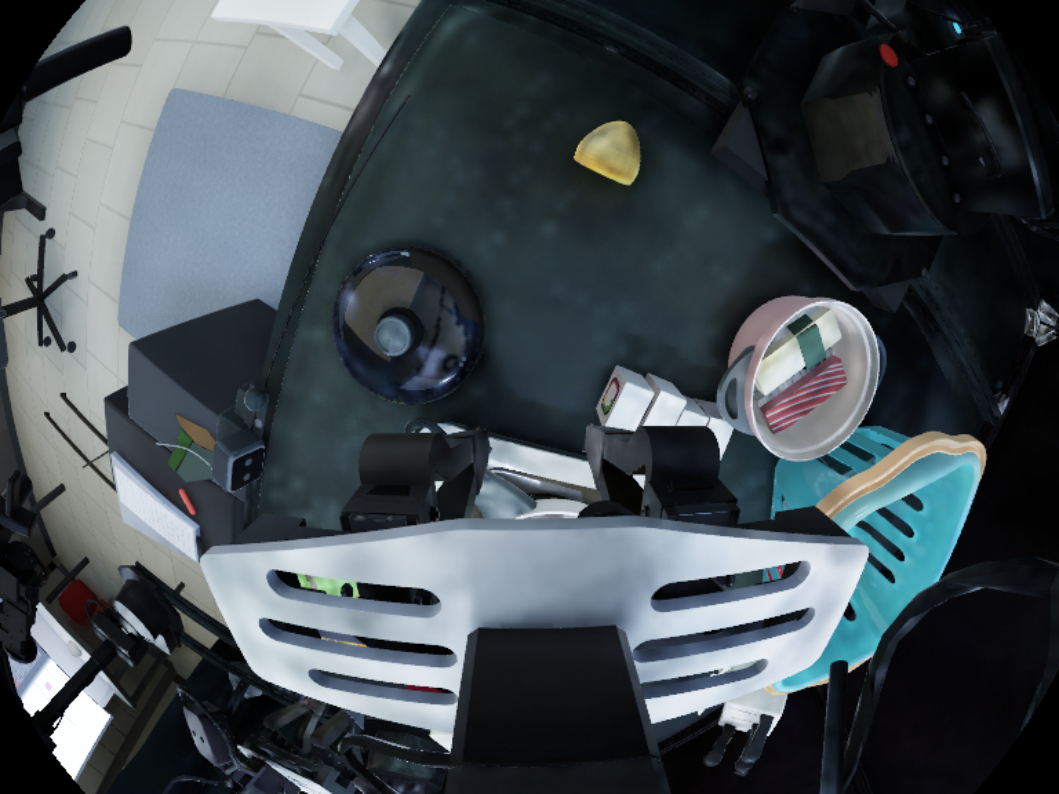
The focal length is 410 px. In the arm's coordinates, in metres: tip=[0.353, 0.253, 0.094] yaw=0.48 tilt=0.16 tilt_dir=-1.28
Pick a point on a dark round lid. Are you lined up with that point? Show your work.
Dark round lid: at (408, 316)
Where the gripper would land: (539, 363)
Gap right in the image: about -0.086 m
Gap up in the image: about 0.038 m
Image right, in the arm's axes = (cos(yaw), sin(yaw)) = (cos(0.48), sin(0.48)) = (0.887, 0.462)
Image up, in the arm's axes = (-sin(yaw), cos(yaw)) = (-0.462, 0.887)
Move = gap right * image right + gap up * image up = -0.086 * (0.887, 0.462) + 0.038 * (-0.462, 0.887) = (-0.094, -0.006) m
Goal = tip + move = (0.353, 0.253) + (-0.094, -0.006) = (0.259, 0.247) m
Distance to move = sqrt((-0.094)^2 + (-0.006)^2) = 0.094 m
Lined up (within 0.02 m)? 0.094 >= 0.02, so no
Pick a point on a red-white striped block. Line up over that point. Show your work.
Red-white striped block: at (779, 418)
Where the gripper would land: (539, 363)
Gap right in the image: about 0.176 m
Gap up in the image: about -0.025 m
Image right, in the arm's axes = (cos(yaw), sin(yaw)) = (cos(0.48), sin(0.48)) = (0.887, 0.462)
Image up, in the arm's axes = (-sin(yaw), cos(yaw)) = (-0.462, 0.887)
Move = gap right * image right + gap up * image up = 0.176 * (0.887, 0.462) + (-0.025) * (-0.462, 0.887) = (0.168, 0.059) m
Goal = tip + move = (0.353, 0.253) + (0.168, 0.059) = (0.521, 0.312) m
Distance to move = sqrt(0.168^2 + 0.059^2) = 0.178 m
Lined up to begin with (within 0.02 m)? 0.178 >= 0.02, so no
